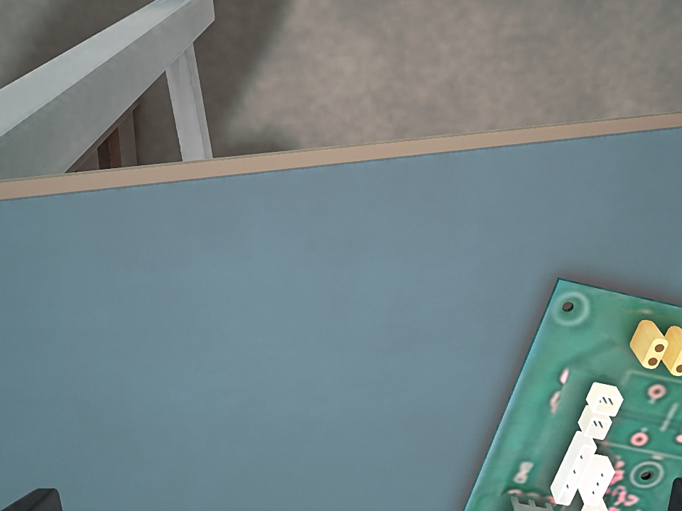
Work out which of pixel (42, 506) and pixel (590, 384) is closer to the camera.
pixel (42, 506)
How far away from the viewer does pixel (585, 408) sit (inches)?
approximately 9.4 inches
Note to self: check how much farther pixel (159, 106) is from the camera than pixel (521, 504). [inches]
approximately 27.5 inches
